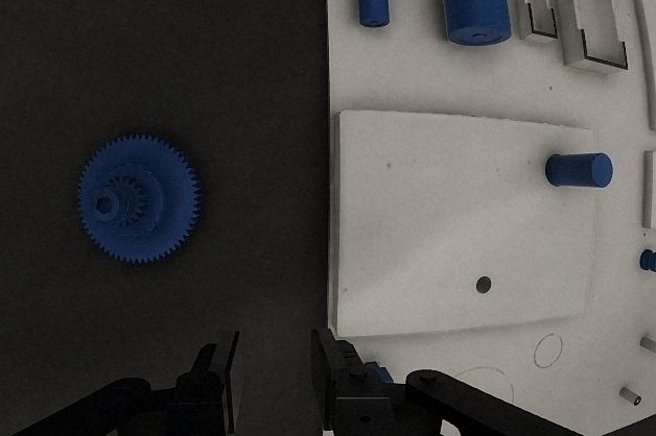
Is the small blue gear at x=135, y=212 left or right of the robot hand?
1. left
2. right
1
How far off are the gripper fingertips from the blue peg at x=575, y=175?
1. 6.2 in
2. 3.2 in
1
Give me the side offset to the large blue gear at x=153, y=162, measured from the fingertips.
1. right 2.3 in
2. left 2.3 in
2
As the gripper's camera sees it, which way, up or down, to aim at the large blue gear at x=153, y=162?
1. up
2. down
1
